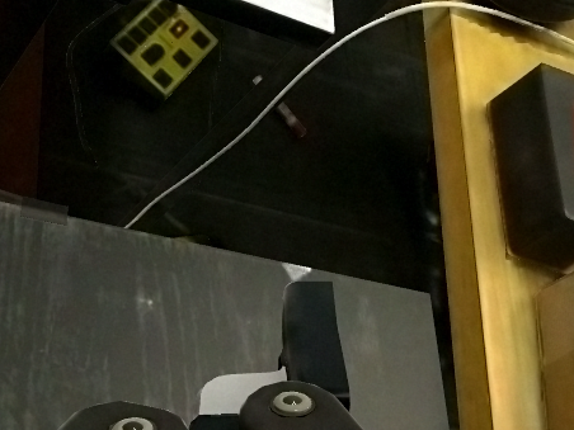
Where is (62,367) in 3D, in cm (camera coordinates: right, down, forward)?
(-10.8, 7.3, 51.7)

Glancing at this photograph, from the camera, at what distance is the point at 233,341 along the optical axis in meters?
0.579

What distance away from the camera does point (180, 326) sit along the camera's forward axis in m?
0.565

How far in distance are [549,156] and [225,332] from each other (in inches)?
9.40

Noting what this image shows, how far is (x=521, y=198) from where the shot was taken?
0.694 meters

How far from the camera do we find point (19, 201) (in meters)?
1.080

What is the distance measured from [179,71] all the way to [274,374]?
1.519 m

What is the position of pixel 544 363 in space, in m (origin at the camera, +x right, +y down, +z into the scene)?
(0.153, 0.089, 0.662)

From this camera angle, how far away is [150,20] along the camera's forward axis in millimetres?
1646

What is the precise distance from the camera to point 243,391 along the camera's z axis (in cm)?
13.7

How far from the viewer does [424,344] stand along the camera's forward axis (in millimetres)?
655

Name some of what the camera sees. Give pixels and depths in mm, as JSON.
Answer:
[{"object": "yellow box", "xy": [166, 55], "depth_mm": 1634}]

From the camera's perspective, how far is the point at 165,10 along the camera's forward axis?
167.2 centimetres
